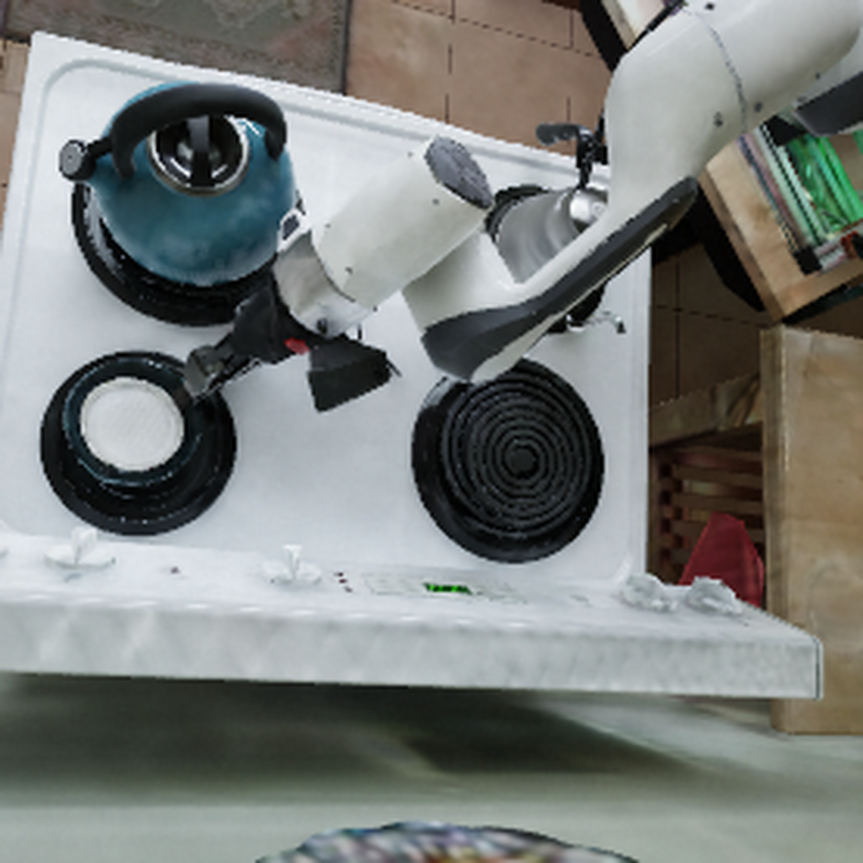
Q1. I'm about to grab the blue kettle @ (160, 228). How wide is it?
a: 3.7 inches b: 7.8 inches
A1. b

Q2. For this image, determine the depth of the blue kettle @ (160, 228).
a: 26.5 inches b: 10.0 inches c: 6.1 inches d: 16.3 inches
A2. a

